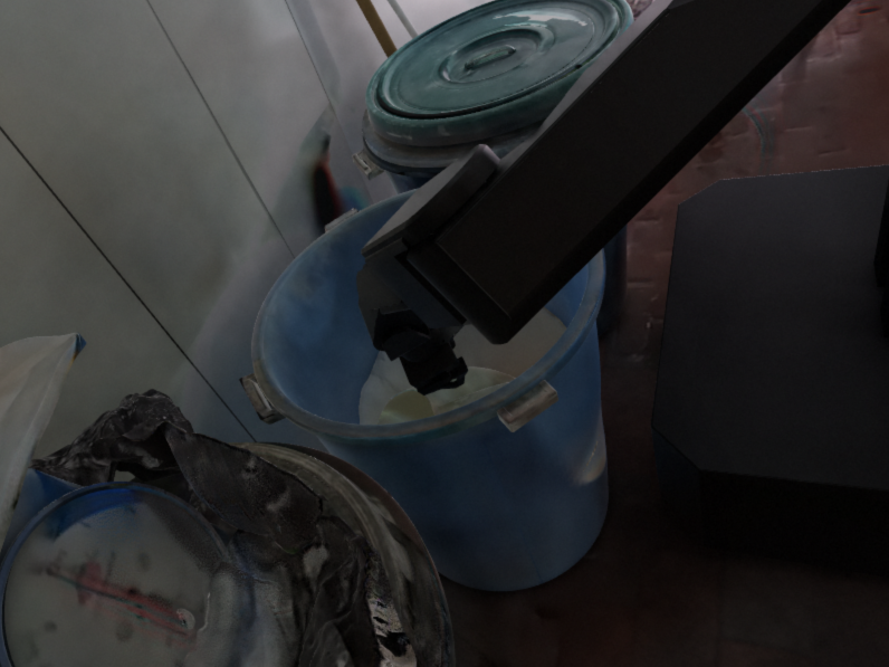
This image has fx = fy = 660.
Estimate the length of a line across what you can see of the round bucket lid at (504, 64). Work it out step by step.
Real size ≈ 42.4 cm
Edges: (368, 114), (634, 17)
Size in pixels = sqrt((634 - 368)^2 + (114 - 17)^2) = 283 px
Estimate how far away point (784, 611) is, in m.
0.906
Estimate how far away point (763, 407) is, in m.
0.859
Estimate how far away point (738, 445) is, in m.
0.837
